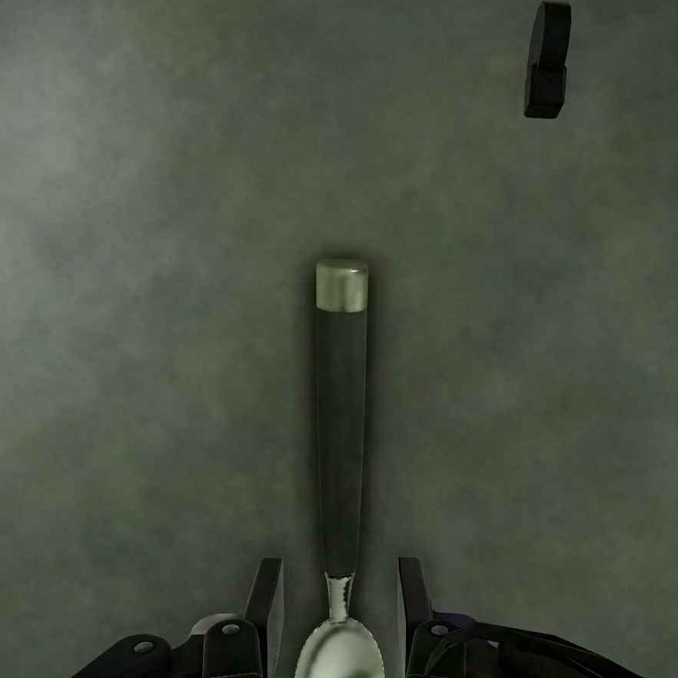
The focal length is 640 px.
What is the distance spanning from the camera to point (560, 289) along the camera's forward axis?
19.7 cm

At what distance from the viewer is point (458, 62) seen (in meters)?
0.190

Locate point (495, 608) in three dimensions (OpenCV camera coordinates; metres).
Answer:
(0.052, 0.089, 0.210)

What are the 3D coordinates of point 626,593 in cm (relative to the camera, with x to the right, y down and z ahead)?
(9.5, 8.4, 20.8)

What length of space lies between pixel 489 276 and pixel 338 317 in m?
0.050

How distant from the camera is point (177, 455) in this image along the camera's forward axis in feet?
0.677

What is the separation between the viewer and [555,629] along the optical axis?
0.210 m

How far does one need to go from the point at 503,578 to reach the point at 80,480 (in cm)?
14.1

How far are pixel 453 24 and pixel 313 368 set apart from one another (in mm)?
111

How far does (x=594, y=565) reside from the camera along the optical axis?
20.7cm

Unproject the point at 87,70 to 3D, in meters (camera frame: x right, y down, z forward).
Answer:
(-0.075, -0.080, 0.193)

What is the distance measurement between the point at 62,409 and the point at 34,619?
0.072m

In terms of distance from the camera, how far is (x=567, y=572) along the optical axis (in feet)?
0.681

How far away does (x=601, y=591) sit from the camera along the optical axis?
0.683 ft

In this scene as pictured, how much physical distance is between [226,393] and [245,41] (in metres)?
0.106

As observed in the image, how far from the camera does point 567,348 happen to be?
0.653 ft

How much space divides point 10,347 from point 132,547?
7.5 cm

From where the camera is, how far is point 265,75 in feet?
0.631
